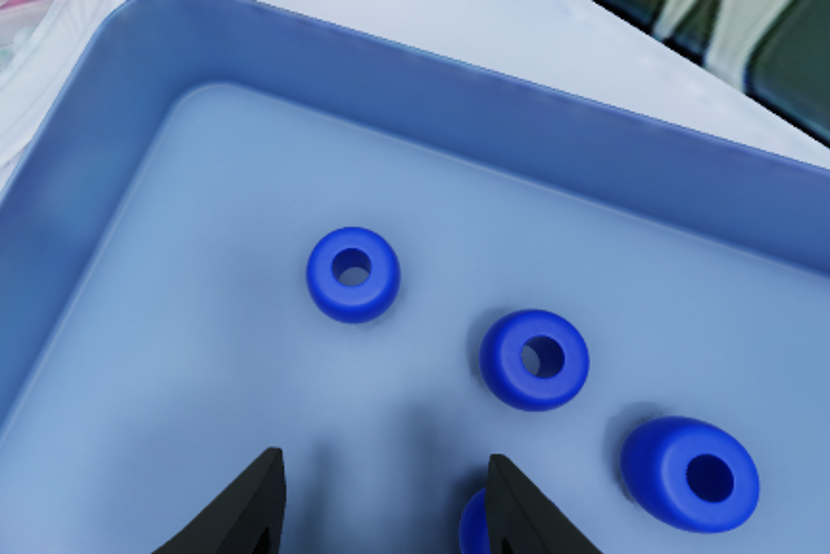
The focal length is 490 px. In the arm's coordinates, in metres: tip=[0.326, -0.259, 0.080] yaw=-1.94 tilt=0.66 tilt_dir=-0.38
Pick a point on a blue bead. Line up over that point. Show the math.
Blue bead: pixel (659, 468)
Spot straight below the gripper: (383, 451)
Gap right in the picture ≈ 0.067 m
Gap up in the picture ≈ 0.000 m
Picture right, in the arm's axes = (cos(yaw), sin(yaw)) = (cos(-1.94), sin(-1.94)) = (-0.361, -0.933)
Picture up, in the arm's axes = (-sin(yaw), cos(yaw)) = (0.933, -0.361)
Move = gap right * picture right + gap up * picture up = 0.067 * (-0.361, -0.933) + 0.000 * (0.933, -0.361) = (-0.024, -0.063) m
Target = tip + move = (0.326, -0.259) + (-0.024, -0.063) = (0.302, -0.322) m
Distance to move = sqrt((-0.024)^2 + (-0.063)^2) = 0.067 m
Lined up to begin with (within 0.02 m)? 0.067 >= 0.02, so no
